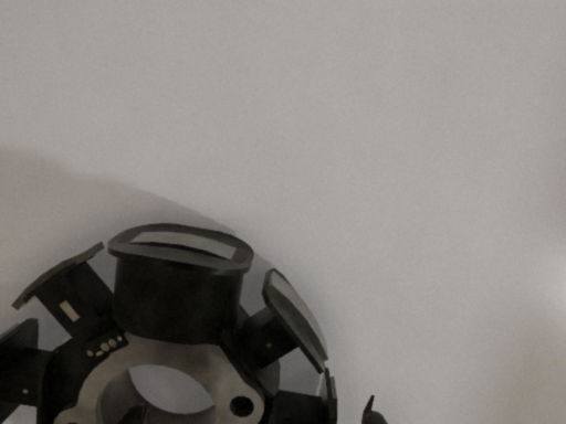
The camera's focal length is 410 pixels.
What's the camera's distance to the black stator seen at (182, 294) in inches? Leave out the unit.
3.3
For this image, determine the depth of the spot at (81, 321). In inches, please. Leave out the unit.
3.7
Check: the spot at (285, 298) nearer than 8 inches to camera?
yes
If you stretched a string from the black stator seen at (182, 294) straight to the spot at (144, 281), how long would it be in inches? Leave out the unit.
0.3
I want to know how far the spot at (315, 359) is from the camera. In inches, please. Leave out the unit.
3.5
